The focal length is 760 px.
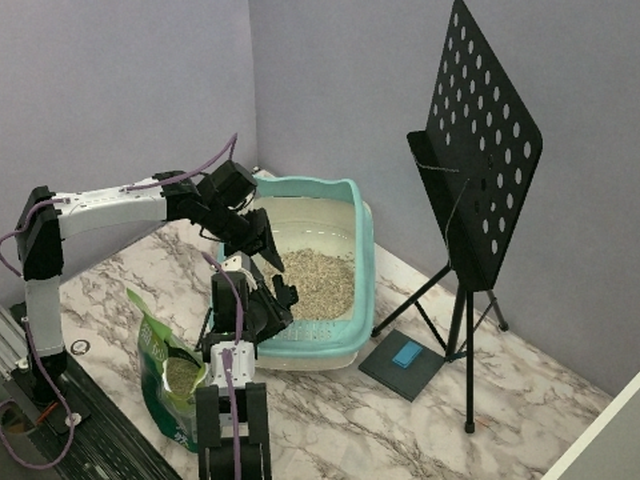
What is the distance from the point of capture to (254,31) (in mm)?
1781

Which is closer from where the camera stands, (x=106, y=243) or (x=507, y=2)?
(x=507, y=2)

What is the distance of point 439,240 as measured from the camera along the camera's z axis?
165.8cm

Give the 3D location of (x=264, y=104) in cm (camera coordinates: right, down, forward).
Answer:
(-13.9, -33.8, 188.6)

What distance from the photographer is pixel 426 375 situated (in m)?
1.50

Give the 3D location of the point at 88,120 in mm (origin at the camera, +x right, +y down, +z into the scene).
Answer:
(-489, -252, 1580)

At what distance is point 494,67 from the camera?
1.06 m

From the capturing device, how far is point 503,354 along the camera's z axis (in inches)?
61.55

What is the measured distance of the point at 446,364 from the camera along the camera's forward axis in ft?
5.06

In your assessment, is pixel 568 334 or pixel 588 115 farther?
pixel 568 334

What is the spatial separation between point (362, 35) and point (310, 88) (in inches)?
9.29

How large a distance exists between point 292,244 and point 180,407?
61.1cm

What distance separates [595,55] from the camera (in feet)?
3.87

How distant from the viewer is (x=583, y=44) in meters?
1.19

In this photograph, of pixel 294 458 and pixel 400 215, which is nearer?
pixel 294 458

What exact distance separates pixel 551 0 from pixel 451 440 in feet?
2.58

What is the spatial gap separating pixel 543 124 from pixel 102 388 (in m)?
0.97
